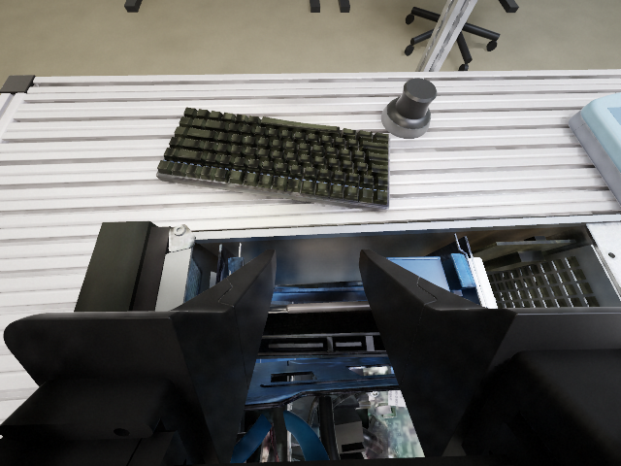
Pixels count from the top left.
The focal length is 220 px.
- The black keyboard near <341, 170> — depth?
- 29.5 centimeters
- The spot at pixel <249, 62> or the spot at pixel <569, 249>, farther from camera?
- The spot at pixel <249, 62>
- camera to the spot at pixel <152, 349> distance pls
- 3.8 centimeters
